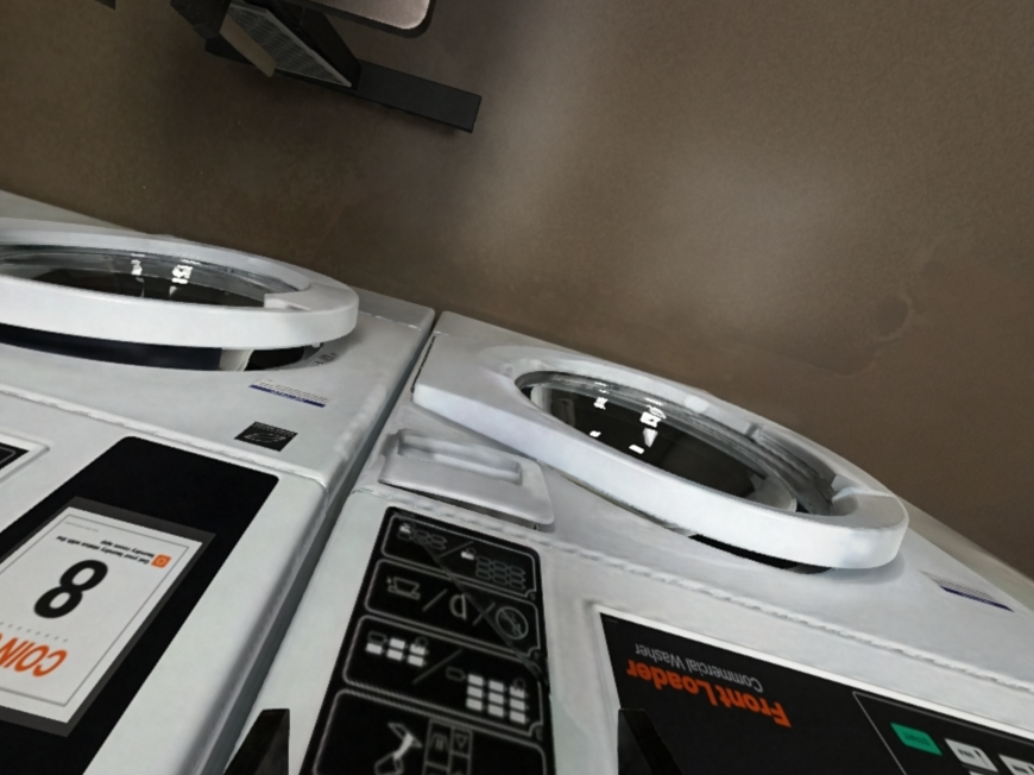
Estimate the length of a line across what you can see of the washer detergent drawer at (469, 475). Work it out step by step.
Physical size ~ 14.6 cm
Edge pixels: (376, 446), (550, 500)
Size in the image = sqrt((550 - 376)**2 + (500 - 446)**2) = 182 px
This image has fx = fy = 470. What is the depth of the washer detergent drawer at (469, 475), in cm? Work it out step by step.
Distance from the camera = focal length * physical size / size in the image = 470 * 14.6 / 182 = 37.7 cm
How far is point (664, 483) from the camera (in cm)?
40.7
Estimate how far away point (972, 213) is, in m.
1.052
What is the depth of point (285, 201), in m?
1.149
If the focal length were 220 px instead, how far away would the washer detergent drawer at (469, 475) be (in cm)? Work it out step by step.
Distance from the camera = focal length * physical size / size in the image = 220 * 14.6 / 182 = 17.6 cm
